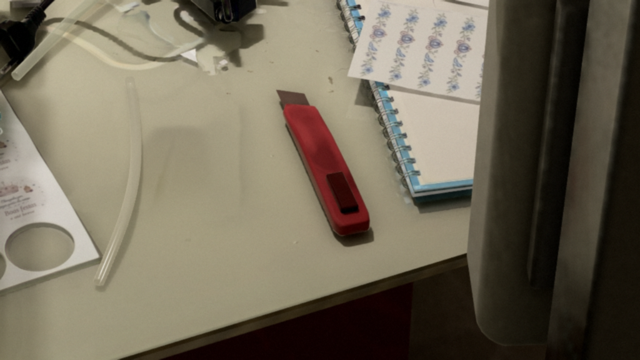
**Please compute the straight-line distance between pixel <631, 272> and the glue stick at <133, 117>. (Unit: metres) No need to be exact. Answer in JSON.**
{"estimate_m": 0.5}

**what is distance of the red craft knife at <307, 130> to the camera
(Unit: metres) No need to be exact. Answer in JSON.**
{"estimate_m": 1.7}

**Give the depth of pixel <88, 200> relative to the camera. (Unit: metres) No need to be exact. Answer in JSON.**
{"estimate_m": 1.6}

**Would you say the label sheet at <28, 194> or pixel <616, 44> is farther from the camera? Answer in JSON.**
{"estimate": "label sheet at <28, 194>"}

